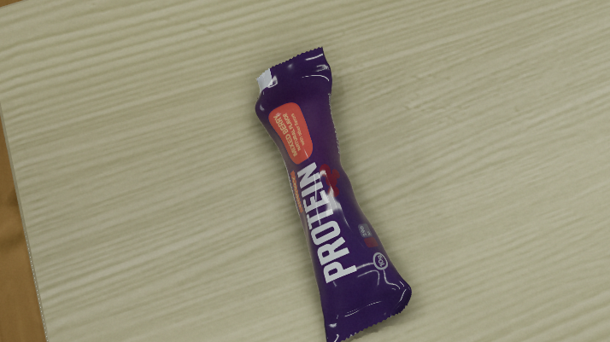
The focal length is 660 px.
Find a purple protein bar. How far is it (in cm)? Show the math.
Pixel: (325, 218)
Endpoints: (277, 65), (372, 325)
Size in the image = sqrt((372 - 277)^2 + (325 - 65)^2) = 277 px
True size ≈ 14.4 cm
Distance = focal length * true size / size in the image = 660 * 14.4 / 277 = 34.3 cm
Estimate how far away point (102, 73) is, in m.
0.373
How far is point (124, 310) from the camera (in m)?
0.327
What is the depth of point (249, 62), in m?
0.378
